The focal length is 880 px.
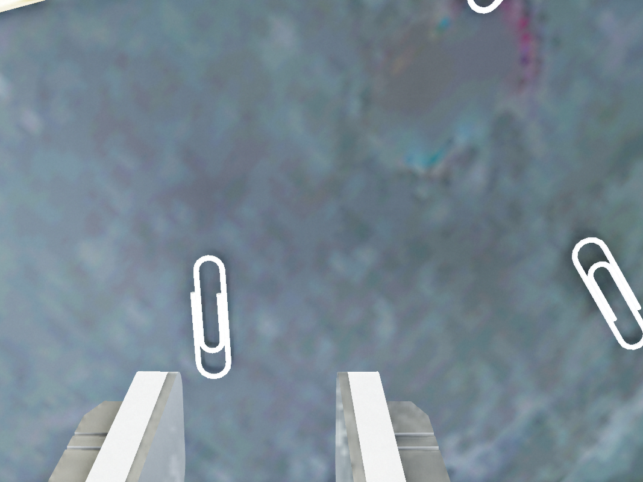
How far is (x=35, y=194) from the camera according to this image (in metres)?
0.184

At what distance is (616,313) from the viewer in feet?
0.635

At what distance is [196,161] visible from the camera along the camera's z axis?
0.600ft

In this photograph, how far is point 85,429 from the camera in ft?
0.432

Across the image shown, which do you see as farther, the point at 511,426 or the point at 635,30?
the point at 511,426

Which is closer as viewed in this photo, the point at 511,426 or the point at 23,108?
the point at 23,108

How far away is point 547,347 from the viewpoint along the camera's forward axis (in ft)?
0.641

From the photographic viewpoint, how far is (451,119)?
0.182 m

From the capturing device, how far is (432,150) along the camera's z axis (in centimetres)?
18.3

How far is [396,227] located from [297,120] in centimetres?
3.1

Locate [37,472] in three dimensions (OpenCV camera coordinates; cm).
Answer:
(-6.5, 5.3, 20.1)

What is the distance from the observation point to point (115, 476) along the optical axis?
112mm

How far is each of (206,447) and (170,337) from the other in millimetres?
28

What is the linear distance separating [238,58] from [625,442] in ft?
0.399

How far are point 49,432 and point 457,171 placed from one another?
108 millimetres

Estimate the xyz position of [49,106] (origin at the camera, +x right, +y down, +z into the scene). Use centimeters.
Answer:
(-5.6, -2.7, 17.9)

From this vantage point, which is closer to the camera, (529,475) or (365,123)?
(365,123)
